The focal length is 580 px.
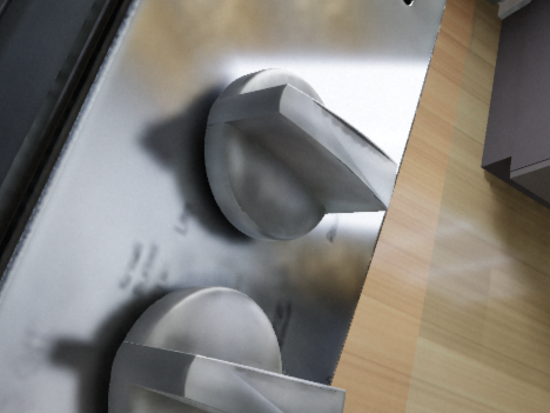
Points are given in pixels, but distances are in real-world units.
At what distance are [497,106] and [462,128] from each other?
0.480 feet

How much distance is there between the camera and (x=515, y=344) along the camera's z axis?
5.006ft

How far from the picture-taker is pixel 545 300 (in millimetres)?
1625

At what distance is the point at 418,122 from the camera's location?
153.6 centimetres

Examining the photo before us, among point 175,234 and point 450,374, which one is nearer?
point 175,234

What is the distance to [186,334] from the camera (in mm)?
136

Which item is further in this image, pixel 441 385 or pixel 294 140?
pixel 441 385

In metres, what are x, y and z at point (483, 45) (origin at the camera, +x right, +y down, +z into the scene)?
(0.634, -0.489, 1.748)

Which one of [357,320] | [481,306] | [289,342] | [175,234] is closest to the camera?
[175,234]

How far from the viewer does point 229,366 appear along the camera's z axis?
12.1 cm

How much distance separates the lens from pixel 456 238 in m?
1.508

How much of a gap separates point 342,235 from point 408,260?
49.00 inches

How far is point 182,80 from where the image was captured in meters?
0.158

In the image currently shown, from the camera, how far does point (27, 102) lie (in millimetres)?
127

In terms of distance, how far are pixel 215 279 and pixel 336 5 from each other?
0.382 feet

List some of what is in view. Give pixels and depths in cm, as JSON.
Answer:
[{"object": "range knob", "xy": [327, 167], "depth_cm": 15.8}]

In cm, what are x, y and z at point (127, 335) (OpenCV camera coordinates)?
(-3.4, 3.0, 13.5)

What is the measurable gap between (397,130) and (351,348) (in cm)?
109.3
